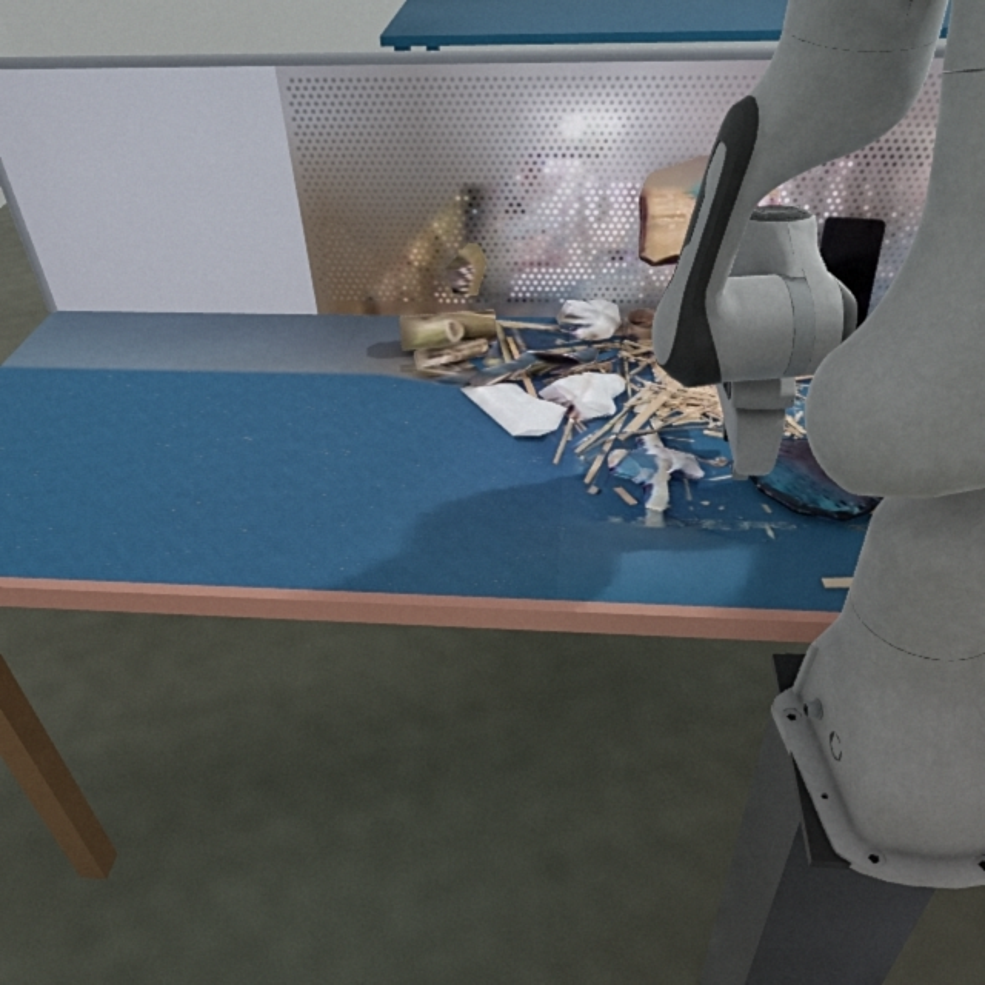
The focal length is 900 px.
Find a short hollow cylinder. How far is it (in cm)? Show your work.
Pixel: (428, 328)
Endpoints: (400, 333), (496, 326)
Span in pixels = √((496 - 400)² + (333 - 326)²) = 96 px
Actual span ≈ 13.6 cm
Distance = focal length · actual span / span in pixels = 900 · 13.6 / 96 = 127.5 cm
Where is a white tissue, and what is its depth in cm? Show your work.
Pixel: (582, 317)
Endpoints: (557, 320), (620, 320)
Span in pixels = 620 - 557 = 63 px
Actual span ≈ 9.6 cm
Distance = focal length · actual span / span in pixels = 900 · 9.6 / 63 = 137.1 cm
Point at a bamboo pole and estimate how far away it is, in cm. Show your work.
Pixel: (444, 357)
Endpoints: (415, 359), (487, 346)
Span in pixels = √((487 - 415)² + (359 - 346)²) = 73 px
Actual span ≈ 10.3 cm
Distance = focal length · actual span / span in pixels = 900 · 10.3 / 73 = 127.0 cm
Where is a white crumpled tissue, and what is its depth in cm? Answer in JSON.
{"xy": [580, 388], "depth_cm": 117.0}
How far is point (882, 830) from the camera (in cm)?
67.7
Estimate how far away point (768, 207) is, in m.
0.877
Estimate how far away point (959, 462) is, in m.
0.527
